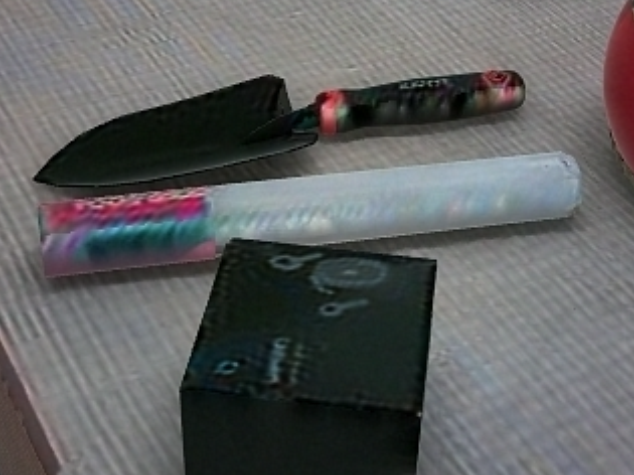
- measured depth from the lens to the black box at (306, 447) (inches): 23.4
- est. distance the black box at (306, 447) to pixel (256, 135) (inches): 12.4
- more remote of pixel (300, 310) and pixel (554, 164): pixel (554, 164)
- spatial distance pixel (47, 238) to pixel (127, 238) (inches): 1.7
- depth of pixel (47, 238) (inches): 29.1
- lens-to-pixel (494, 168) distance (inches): 31.1
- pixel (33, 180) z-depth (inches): 32.7
